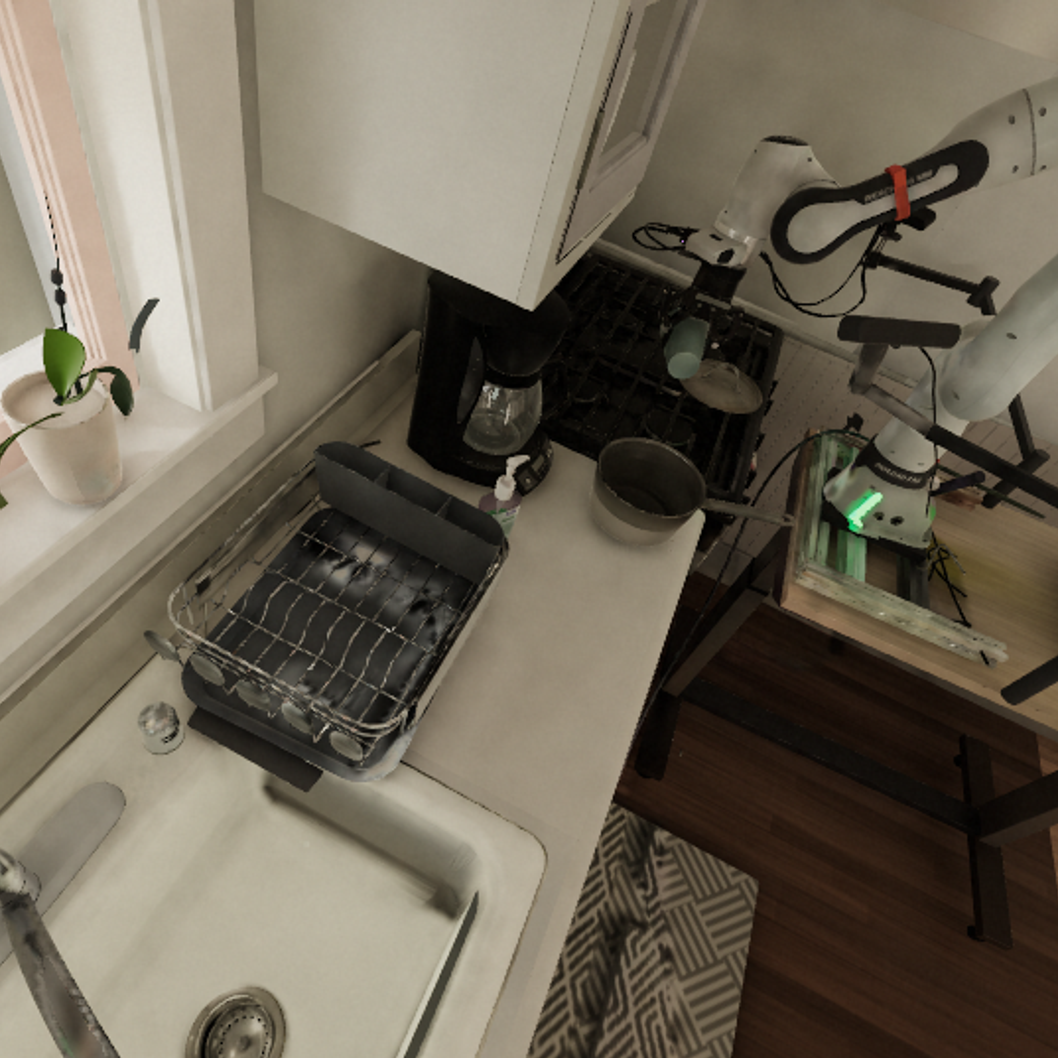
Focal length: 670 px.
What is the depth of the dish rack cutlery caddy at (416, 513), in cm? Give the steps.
Physical size ≈ 29.3 cm
Edges: (315, 459), (496, 556)
Size in pixels = sqrt((496 - 315)^2 + (556 - 459)^2) = 205 px
Depth = focal length * physical size / size in pixels = 670 * 29.3 / 205 = 95.8 cm
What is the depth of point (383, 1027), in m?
0.821
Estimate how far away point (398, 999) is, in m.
0.840
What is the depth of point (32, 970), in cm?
54.8
